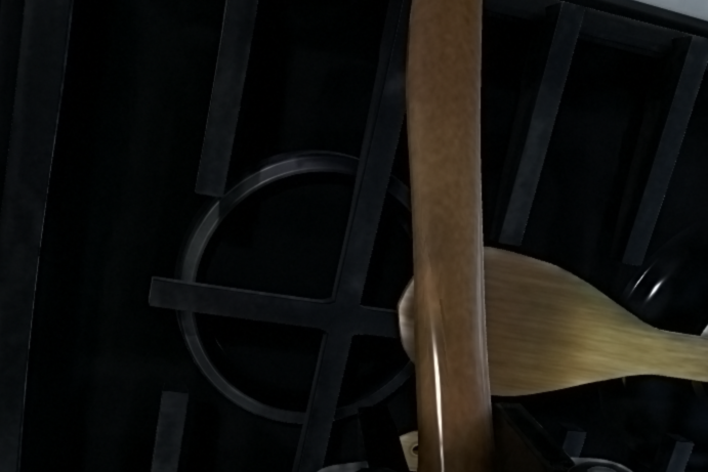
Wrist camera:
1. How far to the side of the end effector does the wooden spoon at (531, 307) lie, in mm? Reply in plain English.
Best guess: 61 millimetres to the right.
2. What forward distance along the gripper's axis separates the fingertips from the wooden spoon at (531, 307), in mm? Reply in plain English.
110 millimetres.
